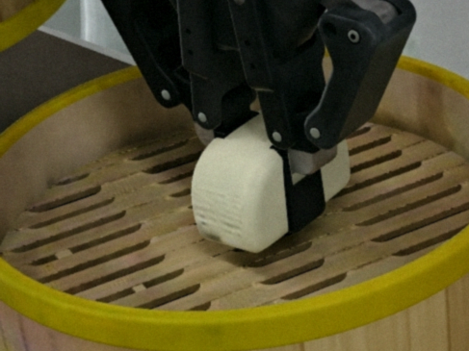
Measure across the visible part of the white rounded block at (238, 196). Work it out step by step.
Real size ≈ 4.6 cm
Edge pixels: (233, 131), (242, 249)
Size in the image = √((242 − 233)² + (249 − 131)²) = 118 px
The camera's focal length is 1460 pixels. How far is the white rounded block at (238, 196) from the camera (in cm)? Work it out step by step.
Depth = focal length × real size / size in the image = 1460 × 4.6 / 118 = 56.9 cm
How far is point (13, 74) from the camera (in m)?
0.81
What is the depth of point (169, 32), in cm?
56.8
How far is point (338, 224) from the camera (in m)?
0.59
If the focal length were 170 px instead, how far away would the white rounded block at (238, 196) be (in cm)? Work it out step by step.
Depth = focal length × real size / size in the image = 170 × 4.6 / 118 = 6.6 cm
